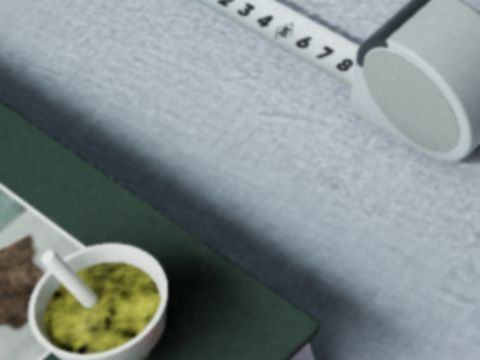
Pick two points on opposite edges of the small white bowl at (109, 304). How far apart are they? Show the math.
True size ≈ 4.1 cm
Edge pixels: (29, 310), (165, 310)
Size in pixels = 165 − 29 = 136 px
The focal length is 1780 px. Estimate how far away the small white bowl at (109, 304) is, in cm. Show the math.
Depth = focal length × true size ÷ size in pixels = 1780 × 4.1 ÷ 136 = 53.7 cm
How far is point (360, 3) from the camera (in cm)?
63.3
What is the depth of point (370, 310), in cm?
54.9
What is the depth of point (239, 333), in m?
0.515
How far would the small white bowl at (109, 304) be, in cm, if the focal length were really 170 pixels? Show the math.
Depth = focal length × true size ÷ size in pixels = 170 × 4.1 ÷ 136 = 5.1 cm
